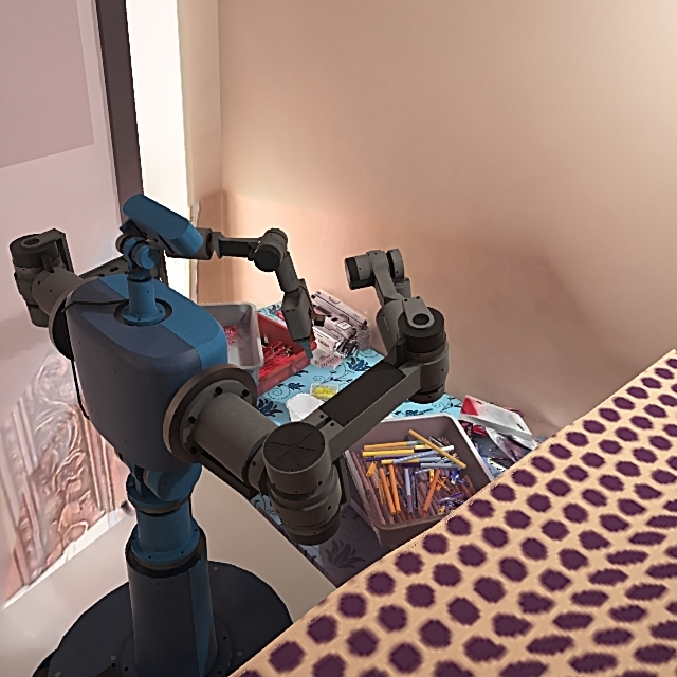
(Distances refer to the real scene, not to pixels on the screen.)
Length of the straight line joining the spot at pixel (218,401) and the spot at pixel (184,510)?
roughly 0.41m
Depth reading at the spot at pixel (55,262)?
roughly 1.35m
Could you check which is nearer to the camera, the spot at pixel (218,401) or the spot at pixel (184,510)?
the spot at pixel (218,401)
